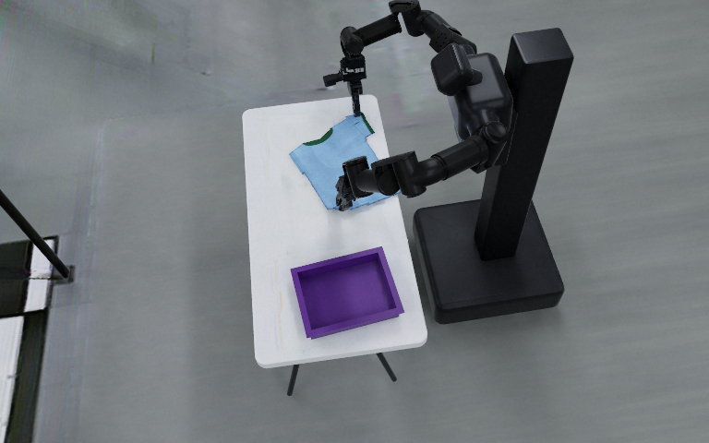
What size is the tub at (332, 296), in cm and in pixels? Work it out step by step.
Physical size: about 34.2 cm
Edges: (299, 304), (394, 281)
Size in pixels = sqrt((394 - 299)^2 + (304 - 281)^2) = 98 px
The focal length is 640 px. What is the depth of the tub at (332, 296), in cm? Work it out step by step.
Distance = focal length * physical size / size in pixels = 640 * 34.2 / 98 = 223.3 cm
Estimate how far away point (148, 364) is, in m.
3.001
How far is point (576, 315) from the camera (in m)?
3.063
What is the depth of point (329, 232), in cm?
247.4
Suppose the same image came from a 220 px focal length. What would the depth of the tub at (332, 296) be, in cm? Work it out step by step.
Distance = focal length * physical size / size in pixels = 220 * 34.2 / 98 = 76.8 cm
